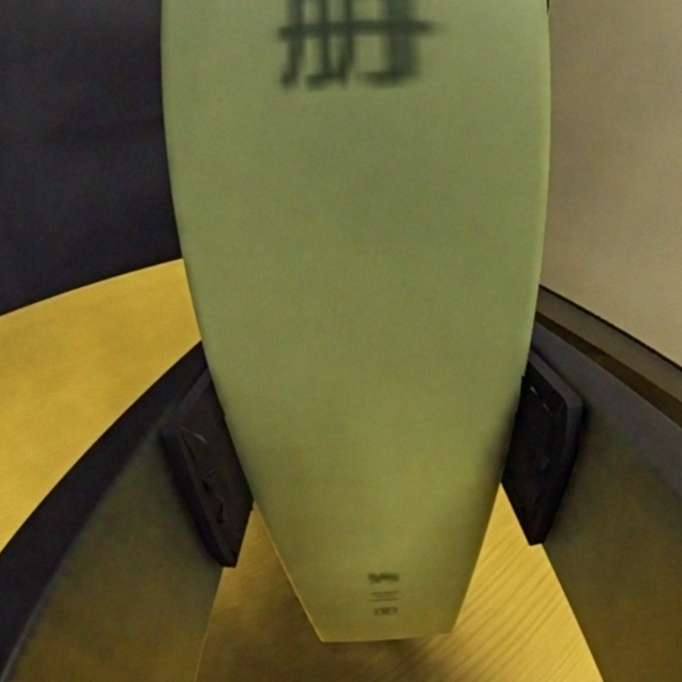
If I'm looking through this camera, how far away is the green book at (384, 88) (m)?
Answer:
approx. 0.031 m
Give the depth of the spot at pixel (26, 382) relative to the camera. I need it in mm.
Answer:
approx. 313 mm
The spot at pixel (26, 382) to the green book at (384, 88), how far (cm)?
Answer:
approx. 44.5 cm
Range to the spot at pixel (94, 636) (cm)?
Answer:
approx. 1.9 cm
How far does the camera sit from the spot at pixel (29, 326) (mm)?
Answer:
approx. 397 mm
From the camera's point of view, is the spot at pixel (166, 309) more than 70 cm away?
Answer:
nope
